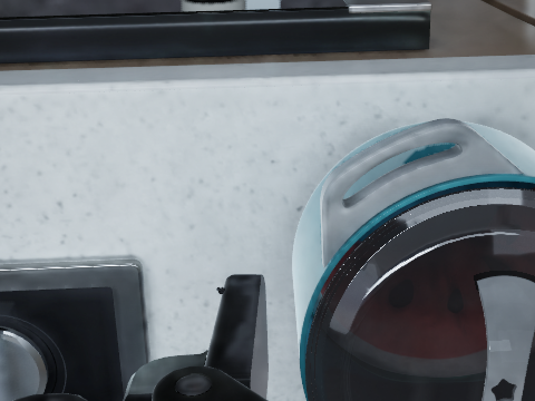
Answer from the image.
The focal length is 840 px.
How far from the tips of my gripper is point (220, 267)? Report lengths in cm. Format: JSON
=> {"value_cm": 17.2}
So is point (76, 33) left of the fingers, or right of them? Format: JSON
=> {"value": "left"}
Please tell me if, in the camera image, the end effector must shift up or down to be aimed at point (76, 33). Format: JSON
=> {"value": "up"}
Teleop check — nudging the hand 60 centimeters forward, would it still be short of point (76, 33)? Format: JSON
=> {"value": false}
